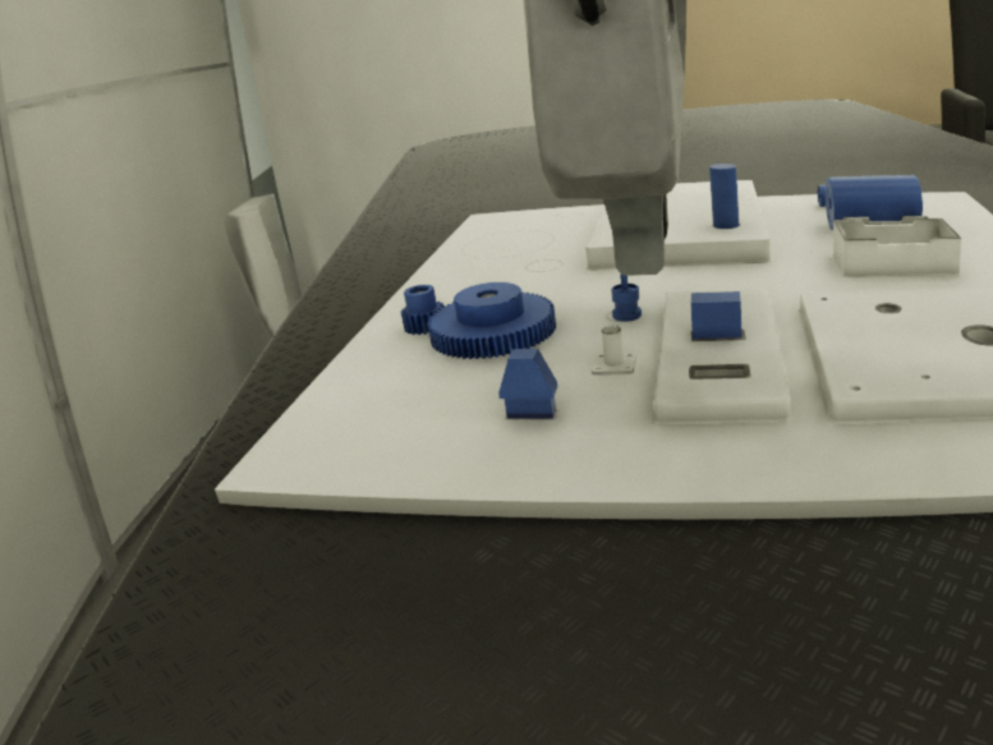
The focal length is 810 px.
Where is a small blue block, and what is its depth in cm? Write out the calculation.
Position in the image: (532, 392)
Edges: (527, 349), (527, 418)
Size in the image = 418 - 349 = 69 px
Real size ≈ 2.7 cm
Depth = focal length × real size / size in the image = 810 × 2.7 / 69 = 31.7 cm
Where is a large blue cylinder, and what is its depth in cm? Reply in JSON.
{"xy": [888, 206], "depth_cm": 43.3}
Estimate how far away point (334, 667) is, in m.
0.213
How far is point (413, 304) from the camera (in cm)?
40.6
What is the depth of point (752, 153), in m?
0.725
